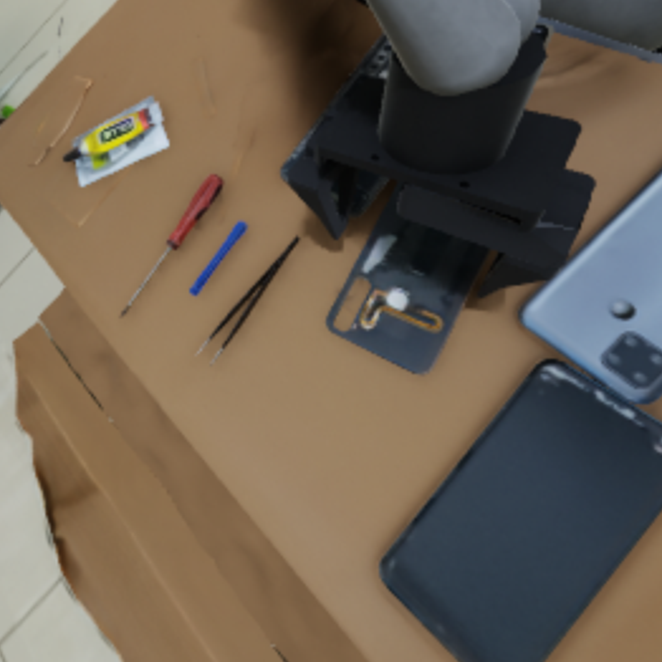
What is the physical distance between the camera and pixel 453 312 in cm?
36.8

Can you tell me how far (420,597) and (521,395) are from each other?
12.7 cm

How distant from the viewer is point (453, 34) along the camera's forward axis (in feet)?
0.59

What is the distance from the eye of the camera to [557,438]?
0.35 meters

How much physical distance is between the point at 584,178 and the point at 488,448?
15.8 cm

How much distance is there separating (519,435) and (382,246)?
13.7 centimetres

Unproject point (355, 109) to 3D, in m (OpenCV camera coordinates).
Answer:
(0.009, -0.122, 0.262)

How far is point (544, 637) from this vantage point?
13.07 inches

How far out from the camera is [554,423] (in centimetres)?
34.8

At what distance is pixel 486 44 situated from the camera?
186 millimetres

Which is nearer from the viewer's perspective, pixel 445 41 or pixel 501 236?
pixel 445 41

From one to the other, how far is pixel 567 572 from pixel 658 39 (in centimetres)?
44.3

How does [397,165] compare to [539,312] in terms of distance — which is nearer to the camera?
[397,165]

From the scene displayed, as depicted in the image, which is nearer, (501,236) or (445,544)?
(501,236)

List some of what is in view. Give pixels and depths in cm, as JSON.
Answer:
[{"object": "black phone", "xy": [493, 584], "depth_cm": 33.7}, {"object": "dark grey phone back cover", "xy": [425, 279], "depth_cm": 37.3}]

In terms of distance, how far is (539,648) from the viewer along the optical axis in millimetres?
331

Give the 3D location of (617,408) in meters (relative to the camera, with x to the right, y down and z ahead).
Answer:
(0.139, 0.030, 0.347)

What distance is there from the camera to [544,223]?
0.841ft
